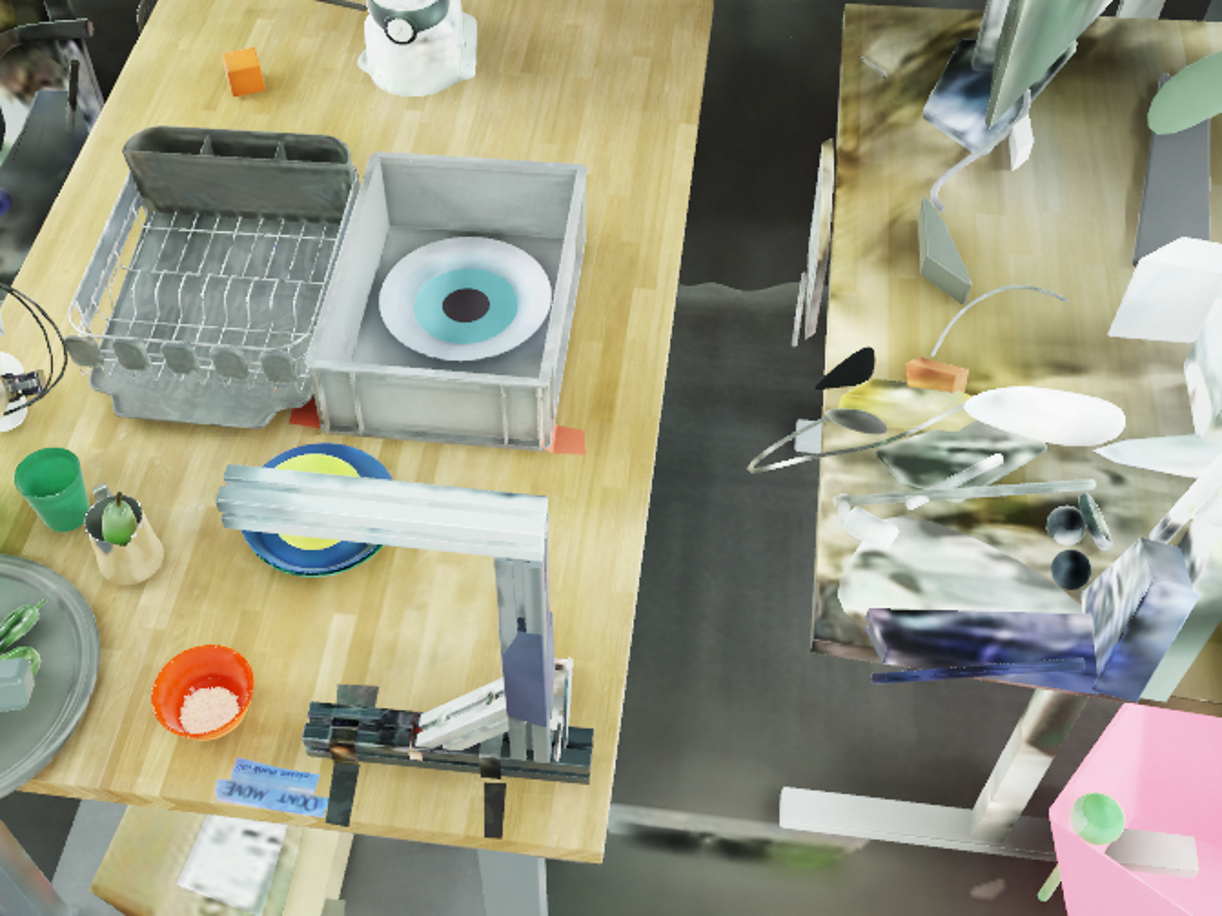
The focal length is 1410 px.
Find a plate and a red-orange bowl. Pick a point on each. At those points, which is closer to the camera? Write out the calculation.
Plate: at (458, 315), depth ≈ 187.4 cm
Red-orange bowl: at (210, 665), depth ≈ 153.7 cm
Compare the depths: 153.7 < 187.4
Closer to the camera: red-orange bowl
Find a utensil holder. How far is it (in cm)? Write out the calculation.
Location: (224, 186)
Edges: (127, 166), (352, 181)
Apparent size = √((352 − 127)² + (181 − 166)²) = 225 px
Actual size ≈ 30.7 cm
Depth = focal length × actual size ÷ apparent size = 1410 × 30.7 ÷ 225 = 192.4 cm
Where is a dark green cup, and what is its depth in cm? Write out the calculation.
Location: (48, 490)
Edges: (32, 508), (81, 468)
Apparent size = √((81 − 32)² + (508 − 468)²) = 63 px
Actual size ≈ 7.2 cm
Depth = focal length × actual size ÷ apparent size = 1410 × 7.2 ÷ 63 = 161.1 cm
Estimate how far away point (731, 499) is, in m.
2.63
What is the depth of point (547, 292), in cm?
187.3
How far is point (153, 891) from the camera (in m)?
1.90
